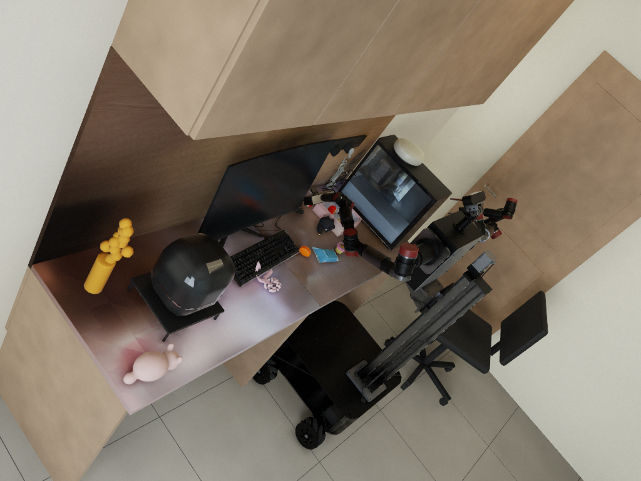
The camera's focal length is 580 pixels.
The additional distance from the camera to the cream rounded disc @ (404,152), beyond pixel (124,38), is 158 centimetres.
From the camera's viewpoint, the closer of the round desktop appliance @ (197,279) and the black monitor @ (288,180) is the round desktop appliance.
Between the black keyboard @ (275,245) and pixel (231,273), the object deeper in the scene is the black keyboard @ (275,245).
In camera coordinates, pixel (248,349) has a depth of 285 centimetres.
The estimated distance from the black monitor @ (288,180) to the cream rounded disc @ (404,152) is 77 centimetres.
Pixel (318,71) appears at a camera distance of 148 centimetres.
